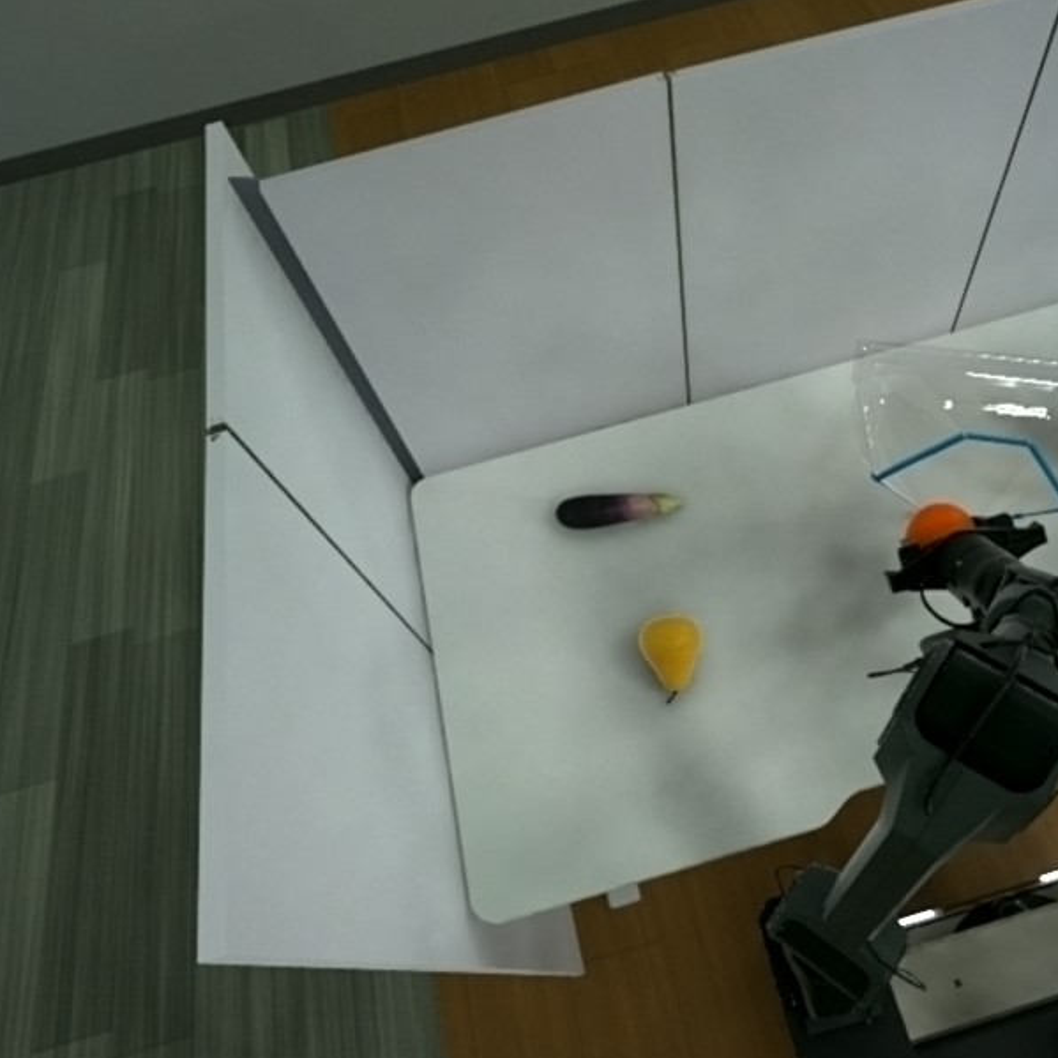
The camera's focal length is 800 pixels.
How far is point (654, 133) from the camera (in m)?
0.814
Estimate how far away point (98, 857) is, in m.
1.676
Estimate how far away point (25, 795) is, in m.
1.756
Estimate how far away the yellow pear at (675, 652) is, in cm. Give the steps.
Actual span ≈ 7.9 cm
Edge pixels: (660, 618), (688, 678)
Apparent span = √((688 − 660)² + (678 − 618)²) = 66 px
Depth = focal length × actual span ÷ apparent span = 800 × 7.9 ÷ 66 = 95.8 cm
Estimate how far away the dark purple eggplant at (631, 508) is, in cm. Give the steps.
Actual span ≈ 16.1 cm
Edge pixels: (554, 514), (676, 506)
Apparent span = √((676 − 554)² + (514 − 506)²) = 122 px
Depth = focal length × actual span ÷ apparent span = 800 × 16.1 ÷ 122 = 105.6 cm
